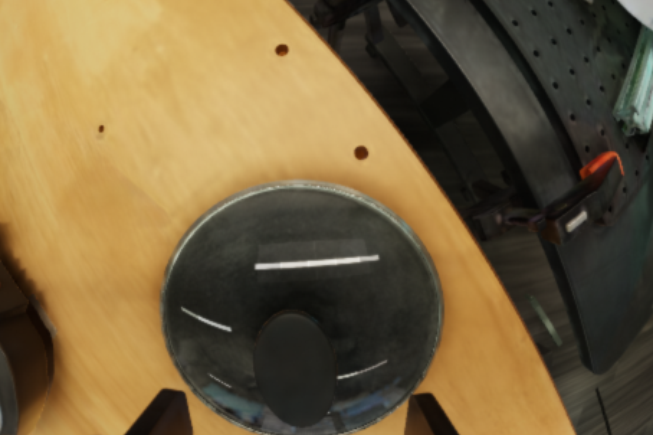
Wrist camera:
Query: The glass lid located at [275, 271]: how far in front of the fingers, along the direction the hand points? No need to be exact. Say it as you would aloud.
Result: seven centimetres
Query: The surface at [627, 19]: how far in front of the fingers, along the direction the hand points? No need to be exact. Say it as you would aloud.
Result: eight centimetres
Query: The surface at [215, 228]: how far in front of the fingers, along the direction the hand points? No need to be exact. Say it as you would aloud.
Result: eight centimetres
